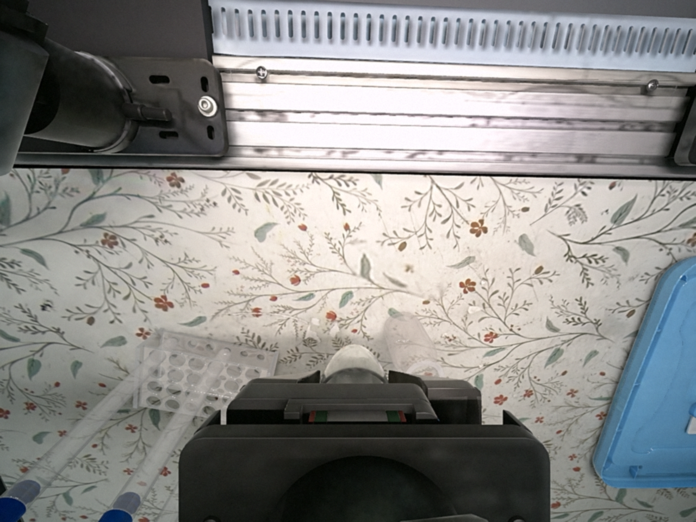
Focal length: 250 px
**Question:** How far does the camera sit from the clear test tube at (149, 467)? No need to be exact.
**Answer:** 16cm

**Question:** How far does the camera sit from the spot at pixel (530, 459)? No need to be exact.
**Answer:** 7cm

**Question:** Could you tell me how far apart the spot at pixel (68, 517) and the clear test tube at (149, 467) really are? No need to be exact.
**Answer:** 41cm

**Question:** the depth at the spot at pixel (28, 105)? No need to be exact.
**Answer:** 13cm

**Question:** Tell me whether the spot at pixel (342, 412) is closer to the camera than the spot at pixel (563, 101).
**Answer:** yes

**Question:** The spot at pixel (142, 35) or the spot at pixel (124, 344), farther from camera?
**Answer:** the spot at pixel (124, 344)

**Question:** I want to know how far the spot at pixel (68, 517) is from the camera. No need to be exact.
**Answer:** 36cm

